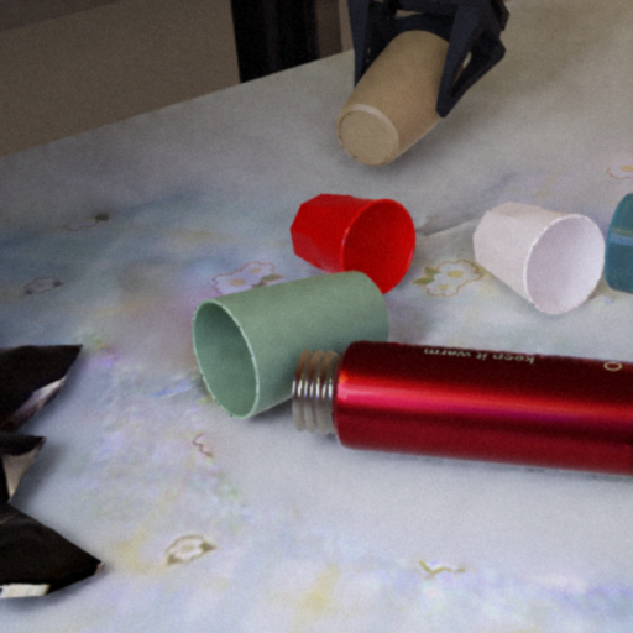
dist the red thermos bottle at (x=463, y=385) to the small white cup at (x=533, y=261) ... 21.8 centimetres
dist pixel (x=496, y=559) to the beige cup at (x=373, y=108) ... 41.9 centimetres
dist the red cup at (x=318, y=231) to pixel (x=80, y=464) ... 22.7 centimetres
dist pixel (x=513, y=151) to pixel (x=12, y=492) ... 50.1 centimetres
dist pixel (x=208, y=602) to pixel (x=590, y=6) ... 80.9 centimetres
